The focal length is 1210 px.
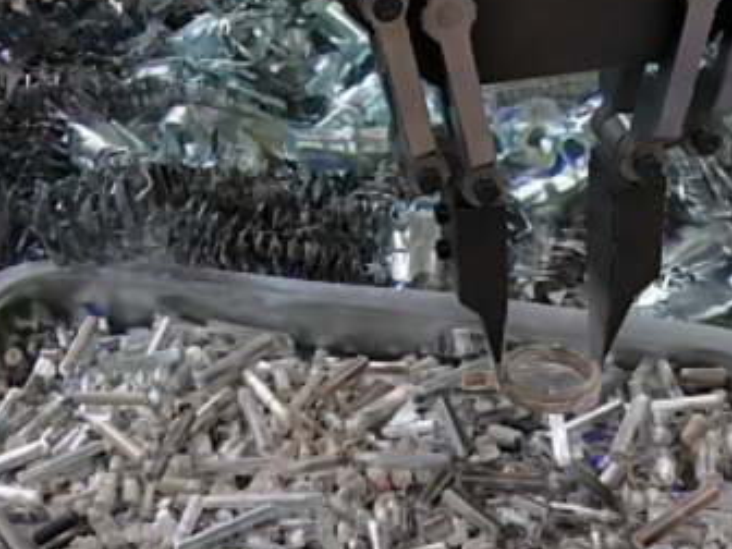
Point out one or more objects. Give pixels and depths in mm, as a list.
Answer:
- small ring (545, 354): 325 mm

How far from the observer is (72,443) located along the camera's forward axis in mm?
334

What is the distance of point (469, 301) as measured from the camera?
290mm

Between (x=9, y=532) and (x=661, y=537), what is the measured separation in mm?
158

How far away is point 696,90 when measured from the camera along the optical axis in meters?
0.271

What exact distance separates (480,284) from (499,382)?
36mm

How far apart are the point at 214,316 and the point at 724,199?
18.0 cm

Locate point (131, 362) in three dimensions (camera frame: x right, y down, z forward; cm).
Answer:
(-7.0, 2.7, 36.0)

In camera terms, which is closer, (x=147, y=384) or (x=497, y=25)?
(x=497, y=25)

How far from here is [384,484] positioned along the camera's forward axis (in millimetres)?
319

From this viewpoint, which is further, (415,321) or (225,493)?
(415,321)

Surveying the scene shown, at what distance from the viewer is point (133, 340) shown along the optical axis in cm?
38.6

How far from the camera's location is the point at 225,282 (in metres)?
0.383

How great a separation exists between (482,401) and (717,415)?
62mm

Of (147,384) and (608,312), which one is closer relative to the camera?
(608,312)

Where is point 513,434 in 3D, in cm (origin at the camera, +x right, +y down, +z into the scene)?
(3.7, 4.1, 32.3)

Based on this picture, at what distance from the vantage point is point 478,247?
0.927 feet

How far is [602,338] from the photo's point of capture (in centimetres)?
30.8
